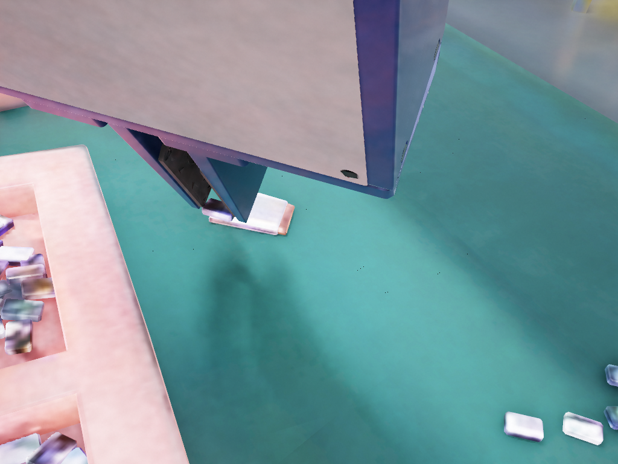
what depth is pixel (510, 223) at
(Unit: m)
0.32 meters
Kindly provide the distance between pixel (380, 5) and pixel (185, 116). (Unit: m)
0.07 meters
Pixel (223, 175) closer than pixel (185, 116)? (yes/no)
no
Compare pixel (142, 167) with pixel (154, 415): which one is closer to the camera?
pixel (154, 415)
